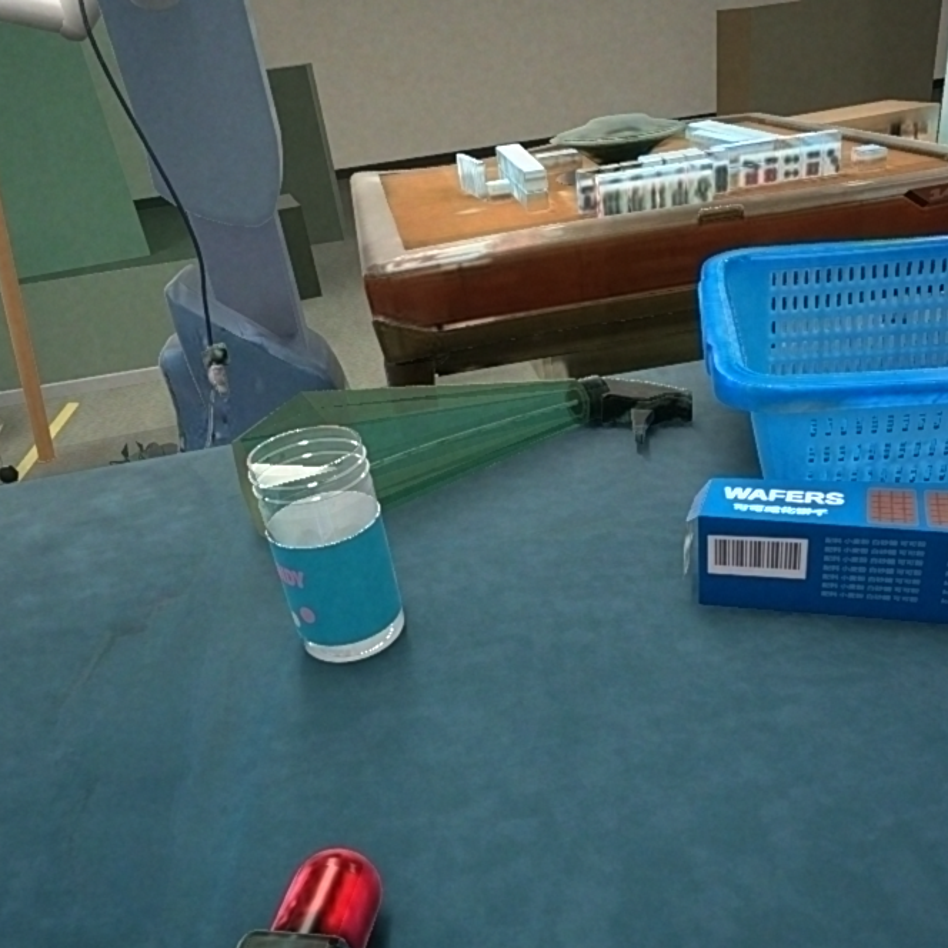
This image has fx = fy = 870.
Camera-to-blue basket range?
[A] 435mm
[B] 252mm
A
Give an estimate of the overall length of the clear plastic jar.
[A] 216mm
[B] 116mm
B
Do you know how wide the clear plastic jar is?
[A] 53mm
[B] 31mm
A
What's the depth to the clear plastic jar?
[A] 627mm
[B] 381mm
B
